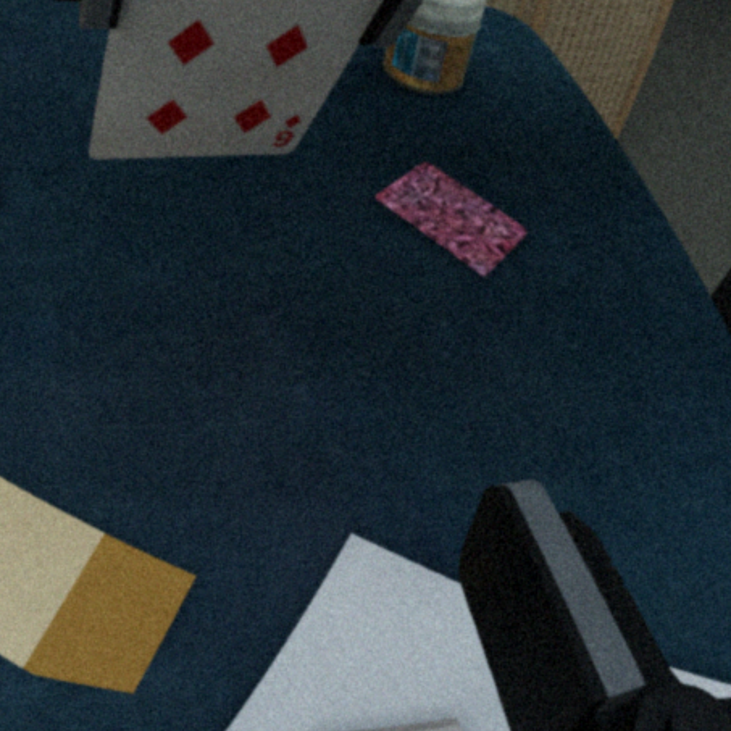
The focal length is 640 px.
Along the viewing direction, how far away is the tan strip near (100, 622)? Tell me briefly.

Along the camera's viewing axis, the tan strip near (100, 622) is 232 mm out.

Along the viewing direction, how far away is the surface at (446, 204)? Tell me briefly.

Along the camera's viewing axis, the surface at (446, 204) is 401 mm out.

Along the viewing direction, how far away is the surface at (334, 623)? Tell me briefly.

Along the camera's viewing axis, the surface at (334, 623) is 252 mm out.

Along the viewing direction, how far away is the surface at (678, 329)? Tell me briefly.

Along the camera's viewing axis, the surface at (678, 329) is 381 mm out.

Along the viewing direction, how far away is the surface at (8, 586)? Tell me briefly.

Along the camera's viewing axis, the surface at (8, 586) is 227 mm out.

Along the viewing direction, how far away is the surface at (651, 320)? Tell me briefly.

Along the camera's viewing axis, the surface at (651, 320) is 381 mm out.

